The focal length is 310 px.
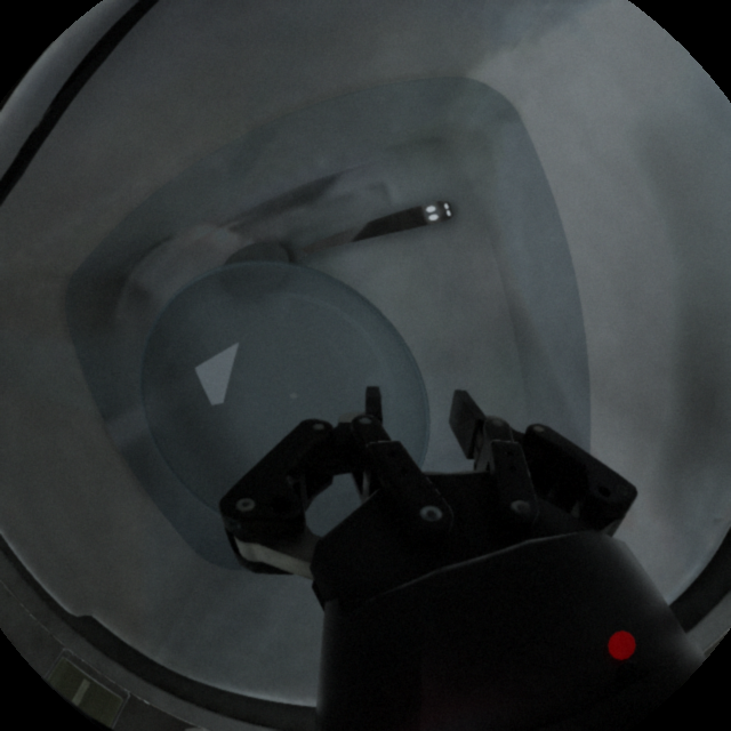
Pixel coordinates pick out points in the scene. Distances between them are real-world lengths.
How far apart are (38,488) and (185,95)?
225mm

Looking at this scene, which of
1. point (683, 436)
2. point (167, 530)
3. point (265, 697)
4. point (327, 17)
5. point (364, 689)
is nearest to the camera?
point (364, 689)

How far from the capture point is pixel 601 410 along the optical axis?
13.6 centimetres

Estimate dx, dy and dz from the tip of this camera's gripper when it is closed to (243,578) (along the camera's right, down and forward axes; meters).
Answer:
(-0.125, 0.150, 0.025)

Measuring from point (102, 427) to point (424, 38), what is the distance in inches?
11.55

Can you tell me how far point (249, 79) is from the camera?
78mm

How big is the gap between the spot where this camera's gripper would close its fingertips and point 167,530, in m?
0.22

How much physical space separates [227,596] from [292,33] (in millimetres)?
329

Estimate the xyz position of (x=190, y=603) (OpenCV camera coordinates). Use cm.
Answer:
(-13.8, 18.7, 16.5)

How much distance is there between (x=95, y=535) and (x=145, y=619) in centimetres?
7.4

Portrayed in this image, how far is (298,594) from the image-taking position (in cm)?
17.6

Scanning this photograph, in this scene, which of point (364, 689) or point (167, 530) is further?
point (167, 530)

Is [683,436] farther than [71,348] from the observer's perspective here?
No

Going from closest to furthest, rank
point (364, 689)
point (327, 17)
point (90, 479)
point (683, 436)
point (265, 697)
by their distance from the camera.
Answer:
point (364, 689)
point (327, 17)
point (683, 436)
point (265, 697)
point (90, 479)

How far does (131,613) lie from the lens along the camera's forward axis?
0.12 m

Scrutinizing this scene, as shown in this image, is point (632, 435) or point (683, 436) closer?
point (683, 436)

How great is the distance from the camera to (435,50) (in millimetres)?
81

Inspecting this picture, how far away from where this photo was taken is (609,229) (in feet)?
0.30

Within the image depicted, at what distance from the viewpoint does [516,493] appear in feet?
0.25

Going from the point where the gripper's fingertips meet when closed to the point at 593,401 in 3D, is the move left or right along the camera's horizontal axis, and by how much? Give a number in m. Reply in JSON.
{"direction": "right", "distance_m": 0.102}

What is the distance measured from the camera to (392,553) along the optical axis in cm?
6.4

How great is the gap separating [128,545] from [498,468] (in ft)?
0.80

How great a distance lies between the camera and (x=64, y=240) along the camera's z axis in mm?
105

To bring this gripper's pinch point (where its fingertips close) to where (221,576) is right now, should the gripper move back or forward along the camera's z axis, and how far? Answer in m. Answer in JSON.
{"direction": "forward", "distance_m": 0.027}

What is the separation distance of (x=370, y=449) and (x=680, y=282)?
126mm

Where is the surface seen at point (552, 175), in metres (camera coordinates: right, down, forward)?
(0.088, -0.089, 0.108)

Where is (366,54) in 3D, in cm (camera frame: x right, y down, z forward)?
(0.0, -12.6, 8.1)
